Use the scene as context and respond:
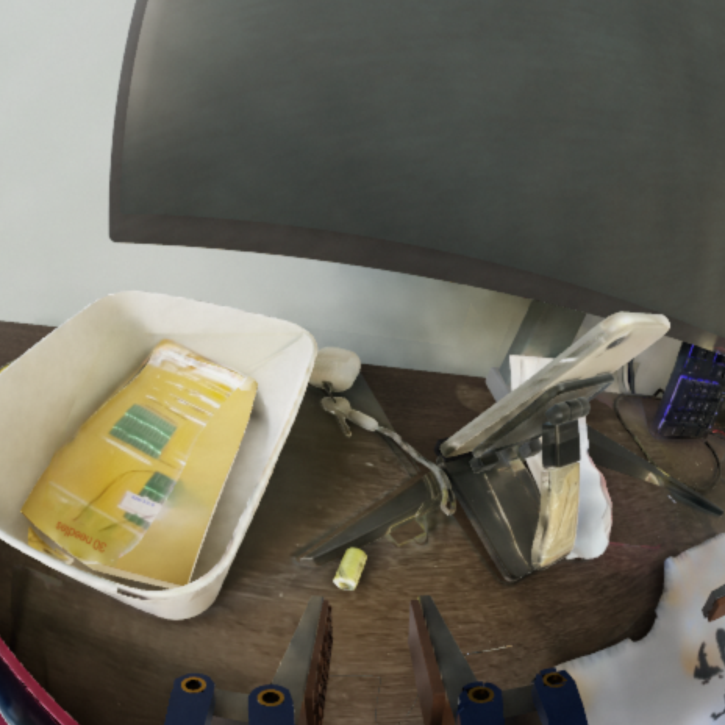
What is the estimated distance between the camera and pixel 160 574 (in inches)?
5.74

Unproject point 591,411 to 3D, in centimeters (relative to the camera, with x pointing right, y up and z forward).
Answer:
(27.0, -5.7, 40.6)

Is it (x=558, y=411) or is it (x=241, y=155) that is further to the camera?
(x=558, y=411)

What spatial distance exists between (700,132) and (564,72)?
5.02 inches

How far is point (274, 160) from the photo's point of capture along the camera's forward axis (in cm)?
17.1

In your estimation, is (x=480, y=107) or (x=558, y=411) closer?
(x=480, y=107)

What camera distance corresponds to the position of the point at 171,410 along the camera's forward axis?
23.6cm

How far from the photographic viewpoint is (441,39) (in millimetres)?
145

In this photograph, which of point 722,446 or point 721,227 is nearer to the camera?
point 721,227

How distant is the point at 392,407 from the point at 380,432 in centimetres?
4.4

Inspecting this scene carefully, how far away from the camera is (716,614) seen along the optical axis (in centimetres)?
8.7

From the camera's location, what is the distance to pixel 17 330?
315 millimetres

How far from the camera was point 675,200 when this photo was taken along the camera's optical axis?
0.195m

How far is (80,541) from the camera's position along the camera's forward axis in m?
0.143

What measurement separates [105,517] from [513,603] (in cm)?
23.6

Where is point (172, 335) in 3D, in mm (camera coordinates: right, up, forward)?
(-133, 20, 252)

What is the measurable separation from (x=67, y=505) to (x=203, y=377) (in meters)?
0.127
